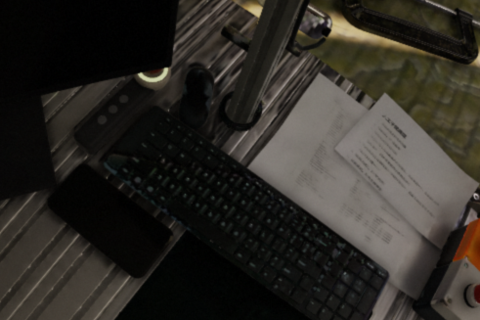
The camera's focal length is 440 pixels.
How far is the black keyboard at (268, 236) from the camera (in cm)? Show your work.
Physical span: about 38.2 cm
Edges: (128, 134), (371, 311)
Span in the image = sqrt((371 - 128)^2 + (311 - 134)^2) = 301 px
Distance from the camera = focal length * physical span / span in the image = 440 * 38.2 / 301 = 55.8 cm
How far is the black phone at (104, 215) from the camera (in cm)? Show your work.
Physical span: about 15.1 cm
Edges: (62, 182), (158, 258)
Span in the image = sqrt((158 - 62)^2 + (258 - 182)^2) = 122 px
Distance from the camera = focal length * physical span / span in the image = 440 * 15.1 / 122 = 54.5 cm
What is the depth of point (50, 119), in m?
0.581
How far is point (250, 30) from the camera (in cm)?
67.0
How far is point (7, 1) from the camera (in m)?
0.313
